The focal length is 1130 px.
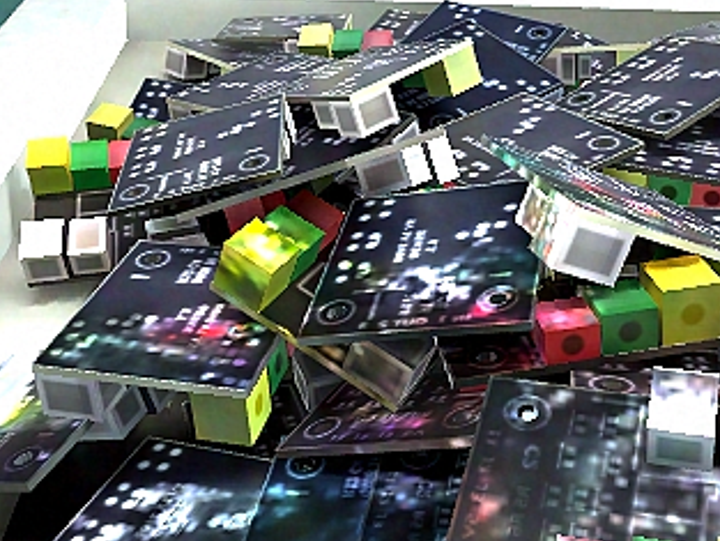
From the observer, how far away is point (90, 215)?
252 mm

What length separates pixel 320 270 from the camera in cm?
18.8

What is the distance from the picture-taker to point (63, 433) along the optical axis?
17.3 centimetres

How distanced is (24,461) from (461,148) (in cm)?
11.2

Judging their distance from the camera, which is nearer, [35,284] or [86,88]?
[35,284]

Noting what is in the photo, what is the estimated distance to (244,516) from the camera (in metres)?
0.170

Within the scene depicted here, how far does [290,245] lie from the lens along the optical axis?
17.7 centimetres

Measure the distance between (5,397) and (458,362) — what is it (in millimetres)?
80

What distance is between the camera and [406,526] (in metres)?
0.158

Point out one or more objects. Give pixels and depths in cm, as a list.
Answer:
- circuit board (601,235): 15.9 cm

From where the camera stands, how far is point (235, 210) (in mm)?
205

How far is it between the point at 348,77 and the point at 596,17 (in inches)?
5.72

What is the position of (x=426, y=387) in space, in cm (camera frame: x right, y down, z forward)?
(1.0, 1.8, 17.7)

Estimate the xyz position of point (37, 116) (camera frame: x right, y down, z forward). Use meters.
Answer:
(-0.080, -0.038, 0.277)

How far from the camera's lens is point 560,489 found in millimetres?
140

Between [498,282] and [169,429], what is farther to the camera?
[169,429]

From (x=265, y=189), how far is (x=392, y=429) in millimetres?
45
